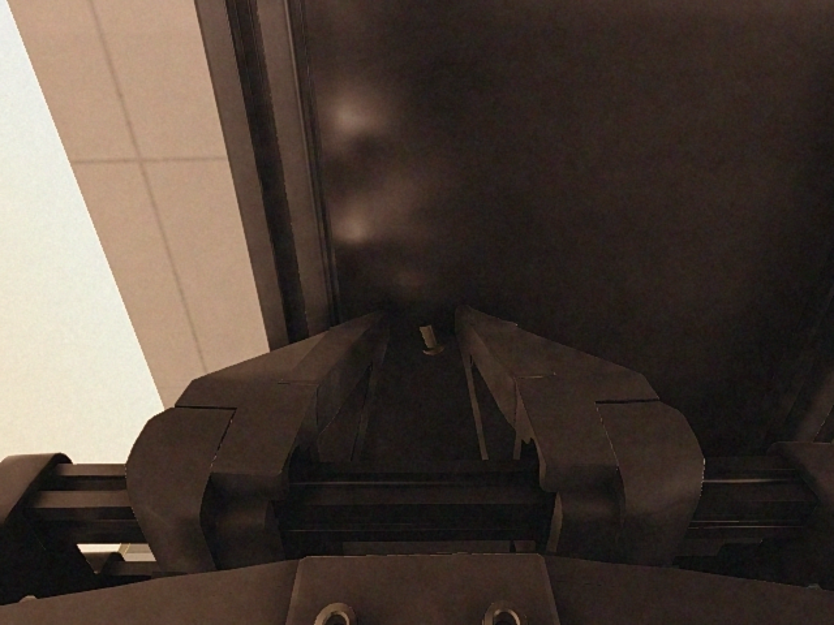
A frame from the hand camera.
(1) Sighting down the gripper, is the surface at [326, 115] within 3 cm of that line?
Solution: nope
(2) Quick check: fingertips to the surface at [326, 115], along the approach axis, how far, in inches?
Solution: About 0.2 in, forward only.
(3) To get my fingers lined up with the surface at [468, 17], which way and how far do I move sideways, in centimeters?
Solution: From here, 1.1 cm to the right.
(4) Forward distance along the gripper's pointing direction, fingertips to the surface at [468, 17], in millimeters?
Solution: Around 5 mm to go.
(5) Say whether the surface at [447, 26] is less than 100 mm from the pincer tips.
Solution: yep
